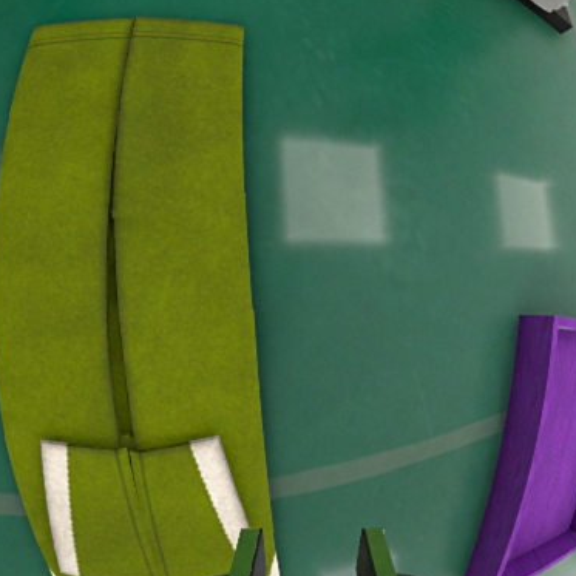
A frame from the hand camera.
from the fingertips, is the box at pixel (562, 402) under 400 mm away
Answer in JSON.
Answer:
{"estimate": true}
